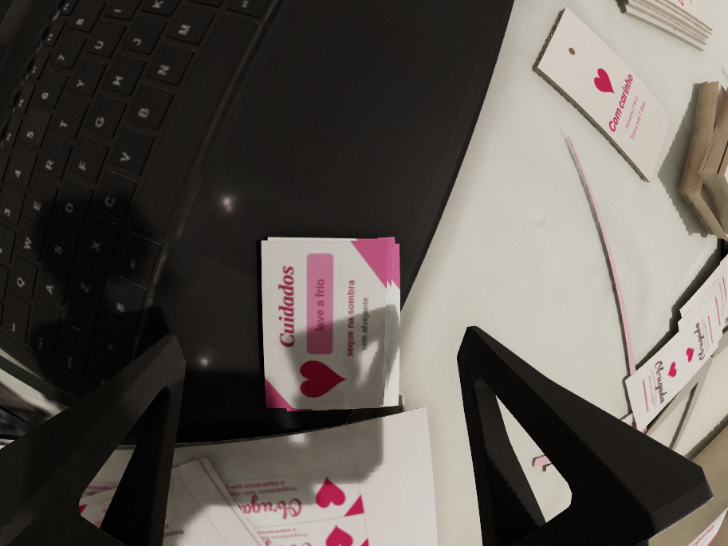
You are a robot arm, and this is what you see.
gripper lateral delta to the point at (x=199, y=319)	Left by 0.046 m.
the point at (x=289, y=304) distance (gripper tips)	0.030 m.
